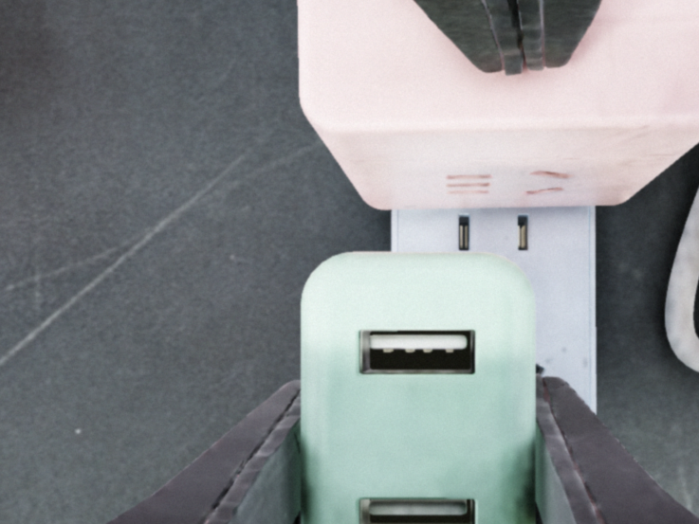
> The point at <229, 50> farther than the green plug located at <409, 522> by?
around 11.4 cm
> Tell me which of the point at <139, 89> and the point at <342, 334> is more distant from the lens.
the point at <139, 89>
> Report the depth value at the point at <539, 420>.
around 7.7 cm
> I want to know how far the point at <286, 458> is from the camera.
around 7.7 cm
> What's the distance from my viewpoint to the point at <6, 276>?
around 19.6 cm
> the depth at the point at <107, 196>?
around 19.5 cm
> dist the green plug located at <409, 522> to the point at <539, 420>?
around 2.0 cm
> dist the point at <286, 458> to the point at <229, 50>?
around 14.2 cm
